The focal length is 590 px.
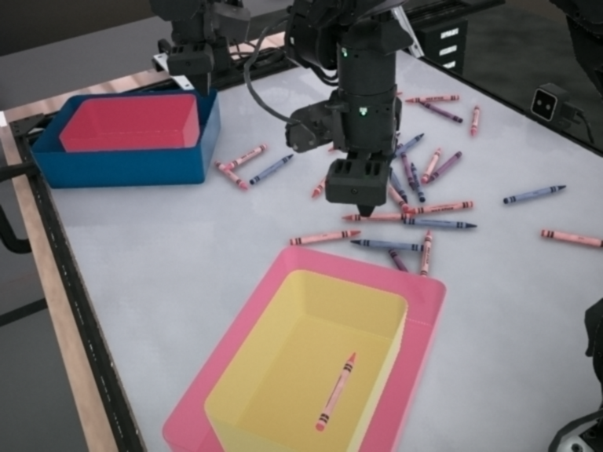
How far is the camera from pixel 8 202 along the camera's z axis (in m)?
2.25

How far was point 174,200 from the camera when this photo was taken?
0.86m

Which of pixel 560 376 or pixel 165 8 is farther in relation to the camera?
pixel 165 8

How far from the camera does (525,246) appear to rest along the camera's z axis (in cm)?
72.8

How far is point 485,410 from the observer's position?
55.8 cm

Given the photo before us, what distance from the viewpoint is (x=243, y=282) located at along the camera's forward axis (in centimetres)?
71.6

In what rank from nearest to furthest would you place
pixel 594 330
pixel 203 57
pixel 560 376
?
pixel 594 330 → pixel 560 376 → pixel 203 57

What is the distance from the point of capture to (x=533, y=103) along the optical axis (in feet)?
3.10

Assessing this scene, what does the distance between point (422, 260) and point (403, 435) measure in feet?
0.77

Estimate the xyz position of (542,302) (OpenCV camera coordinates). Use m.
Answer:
(0.269, 0.085, 0.656)

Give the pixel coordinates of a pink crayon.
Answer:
[343,374]

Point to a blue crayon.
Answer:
(406, 220)

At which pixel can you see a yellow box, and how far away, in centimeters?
(308,360), 60.4 centimeters

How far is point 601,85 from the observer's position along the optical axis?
0.36 metres

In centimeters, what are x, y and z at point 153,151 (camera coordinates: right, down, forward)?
(-21.2, -10.7, 84.3)

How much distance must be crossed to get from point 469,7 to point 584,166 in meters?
0.61

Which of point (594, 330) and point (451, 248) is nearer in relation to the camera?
point (594, 330)

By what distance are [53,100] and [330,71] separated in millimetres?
545

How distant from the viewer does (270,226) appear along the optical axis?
0.80 meters

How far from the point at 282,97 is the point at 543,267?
576 mm
